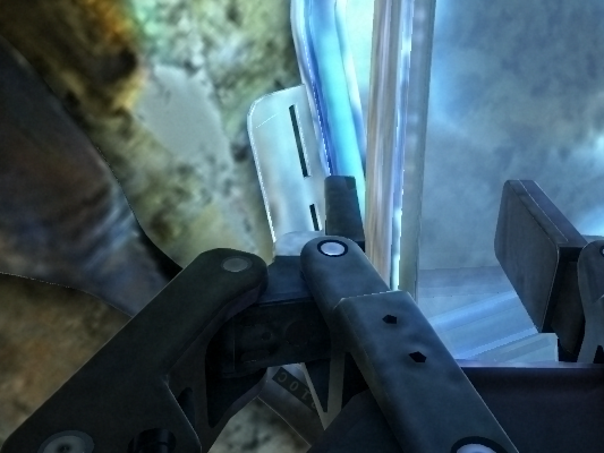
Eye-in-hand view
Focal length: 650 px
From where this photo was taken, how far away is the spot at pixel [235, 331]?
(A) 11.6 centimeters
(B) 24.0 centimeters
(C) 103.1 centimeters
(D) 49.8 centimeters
(A)
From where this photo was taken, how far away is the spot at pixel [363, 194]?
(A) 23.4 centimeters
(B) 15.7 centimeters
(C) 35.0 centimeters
(A)
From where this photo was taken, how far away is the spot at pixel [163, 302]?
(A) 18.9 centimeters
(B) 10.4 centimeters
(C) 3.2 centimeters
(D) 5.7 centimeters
(B)
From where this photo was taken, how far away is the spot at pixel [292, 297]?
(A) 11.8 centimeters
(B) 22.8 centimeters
(A)
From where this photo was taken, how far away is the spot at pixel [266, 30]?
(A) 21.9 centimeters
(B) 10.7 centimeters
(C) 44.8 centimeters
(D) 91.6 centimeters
(A)
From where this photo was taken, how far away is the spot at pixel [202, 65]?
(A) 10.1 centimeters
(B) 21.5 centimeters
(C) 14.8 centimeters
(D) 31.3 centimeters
(B)
